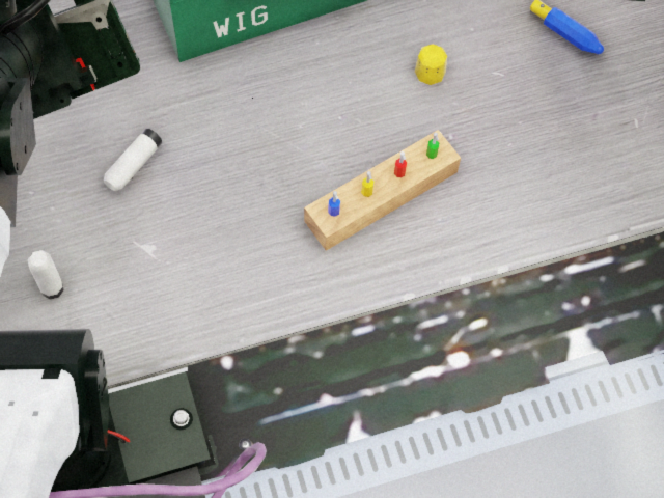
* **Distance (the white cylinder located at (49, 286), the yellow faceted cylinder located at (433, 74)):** 37 cm
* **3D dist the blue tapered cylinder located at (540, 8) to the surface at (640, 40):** 9 cm
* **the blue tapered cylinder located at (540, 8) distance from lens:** 109 cm
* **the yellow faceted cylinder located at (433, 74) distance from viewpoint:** 105 cm
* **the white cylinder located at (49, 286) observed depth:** 96 cm
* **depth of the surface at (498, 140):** 105 cm
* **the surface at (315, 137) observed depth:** 105 cm
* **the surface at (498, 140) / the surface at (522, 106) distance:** 4 cm
